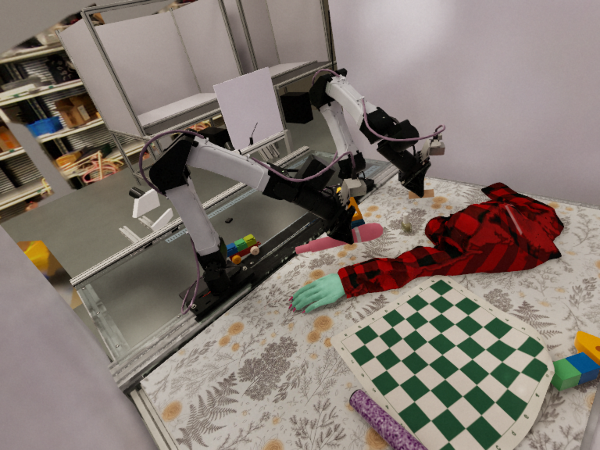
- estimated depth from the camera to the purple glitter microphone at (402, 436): 513 millimetres
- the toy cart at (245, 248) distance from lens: 1032 millimetres
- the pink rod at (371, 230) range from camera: 868 millimetres
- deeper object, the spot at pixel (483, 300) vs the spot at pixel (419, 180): the spot at pixel (419, 180)
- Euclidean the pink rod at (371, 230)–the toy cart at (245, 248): 403 millimetres
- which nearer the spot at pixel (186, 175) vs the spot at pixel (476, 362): the spot at pixel (476, 362)
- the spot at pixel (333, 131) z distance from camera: 1122 millimetres
